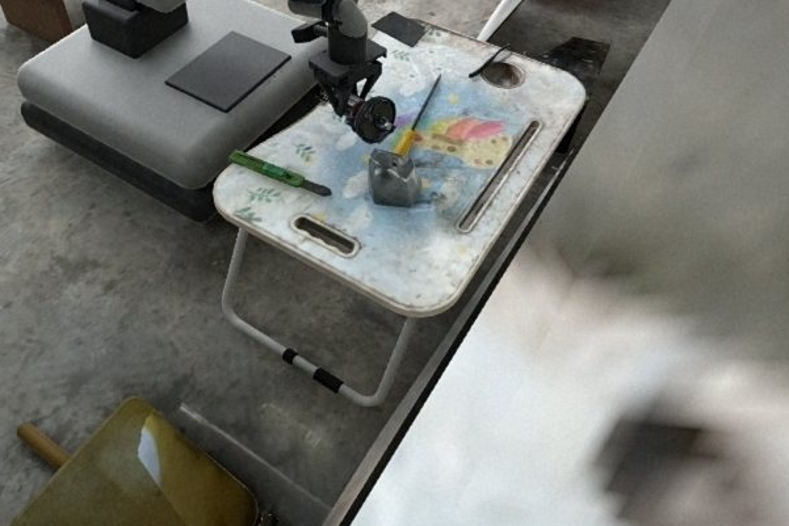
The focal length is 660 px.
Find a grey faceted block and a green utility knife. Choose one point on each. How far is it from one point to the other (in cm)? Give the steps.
Grey faceted block: pixel (389, 175), depth ≈ 92.4 cm
Green utility knife: pixel (240, 156), depth ≈ 102.1 cm
Gap in the image plane ≈ 22.1 cm
Depth gap = 102.1 - 92.4 = 9.7 cm
Total distance = sqrt(gap in the image plane^2 + depth gap^2) = sqrt(22.1^2 + 9.7^2) = 24.1 cm
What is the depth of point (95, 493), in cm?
87.5
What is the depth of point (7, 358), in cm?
107.0
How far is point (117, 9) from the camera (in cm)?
122.7
